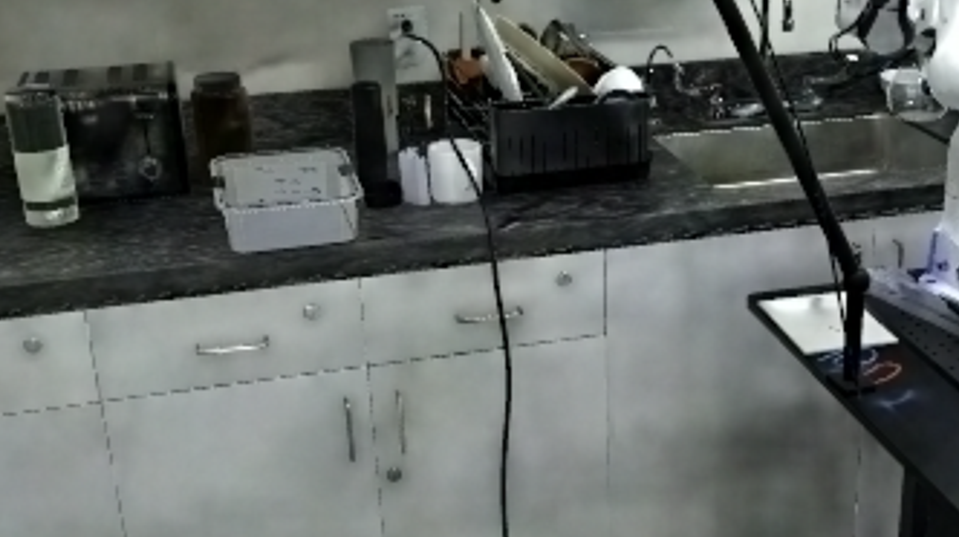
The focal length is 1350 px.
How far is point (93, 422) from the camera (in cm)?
205.2
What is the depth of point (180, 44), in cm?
245.7
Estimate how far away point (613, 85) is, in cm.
232.3
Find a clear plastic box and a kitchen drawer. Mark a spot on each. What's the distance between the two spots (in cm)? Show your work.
Clear plastic box: pixel (298, 194), depth ~ 206.4 cm
Kitchen drawer: pixel (131, 365), depth ~ 203.8 cm
Difference in the image plane ~ 35.7 cm
Depth difference = 206.4 - 203.8 = 2.6 cm
Total distance = sqrt(difference in the image plane**2 + depth difference**2) = sqrt(35.7**2 + 2.6**2) = 35.8 cm
